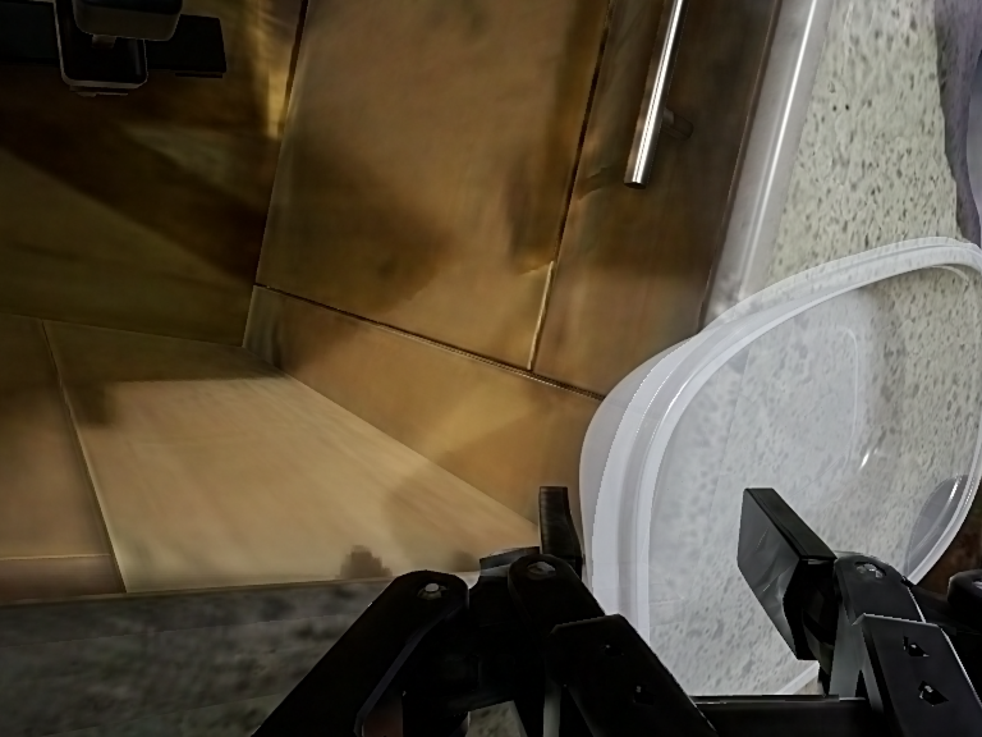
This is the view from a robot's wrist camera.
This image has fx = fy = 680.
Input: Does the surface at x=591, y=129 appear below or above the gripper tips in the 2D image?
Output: above
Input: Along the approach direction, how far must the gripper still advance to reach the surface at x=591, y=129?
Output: 26.7 cm
